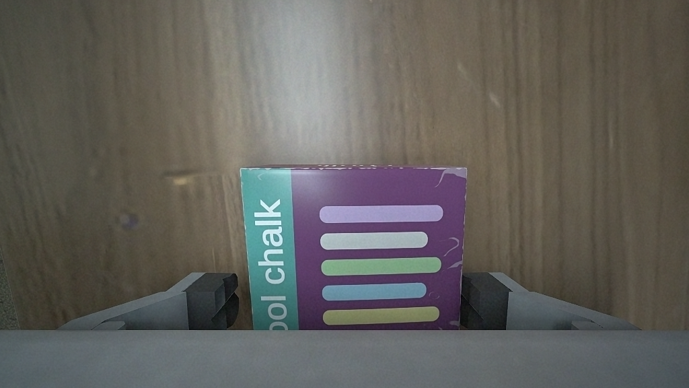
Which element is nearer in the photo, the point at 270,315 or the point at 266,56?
the point at 270,315

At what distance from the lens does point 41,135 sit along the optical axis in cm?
11.8

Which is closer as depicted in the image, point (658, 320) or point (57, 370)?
point (57, 370)

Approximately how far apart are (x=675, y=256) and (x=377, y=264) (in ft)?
0.467

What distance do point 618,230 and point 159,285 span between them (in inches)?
8.18

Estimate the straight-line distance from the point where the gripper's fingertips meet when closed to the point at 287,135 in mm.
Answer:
67

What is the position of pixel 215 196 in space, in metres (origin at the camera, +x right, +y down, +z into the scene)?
(-0.056, 0.001, 0.122)

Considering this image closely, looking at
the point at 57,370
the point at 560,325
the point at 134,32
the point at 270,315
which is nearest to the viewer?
the point at 57,370

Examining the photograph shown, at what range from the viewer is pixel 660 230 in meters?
0.123

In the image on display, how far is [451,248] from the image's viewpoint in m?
0.089

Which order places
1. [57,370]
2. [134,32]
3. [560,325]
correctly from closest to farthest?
[57,370], [560,325], [134,32]

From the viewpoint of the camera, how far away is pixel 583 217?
4.80 inches

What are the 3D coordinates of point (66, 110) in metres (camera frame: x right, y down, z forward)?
(-0.117, -0.035, 0.117)

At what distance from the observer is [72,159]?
0.120 metres

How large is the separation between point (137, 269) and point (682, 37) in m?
0.251

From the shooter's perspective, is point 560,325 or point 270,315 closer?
point 560,325

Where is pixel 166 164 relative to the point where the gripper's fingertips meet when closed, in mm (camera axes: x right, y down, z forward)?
(-78, -48, 19)

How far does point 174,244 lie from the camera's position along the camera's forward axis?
0.409ft

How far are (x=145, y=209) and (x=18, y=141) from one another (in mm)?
60

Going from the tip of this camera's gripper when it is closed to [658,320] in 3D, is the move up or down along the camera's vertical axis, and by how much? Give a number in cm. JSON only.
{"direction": "down", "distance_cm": 2.4}

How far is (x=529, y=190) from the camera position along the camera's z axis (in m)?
0.121

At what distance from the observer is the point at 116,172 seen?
120mm

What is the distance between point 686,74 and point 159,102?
0.717 ft

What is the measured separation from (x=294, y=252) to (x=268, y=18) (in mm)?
93

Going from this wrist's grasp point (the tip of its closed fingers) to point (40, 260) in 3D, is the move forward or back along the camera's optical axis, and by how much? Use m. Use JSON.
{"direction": "forward", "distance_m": 0.025}

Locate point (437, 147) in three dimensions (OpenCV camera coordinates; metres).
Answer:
(0.039, -0.020, 0.118)

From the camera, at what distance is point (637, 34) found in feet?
0.367
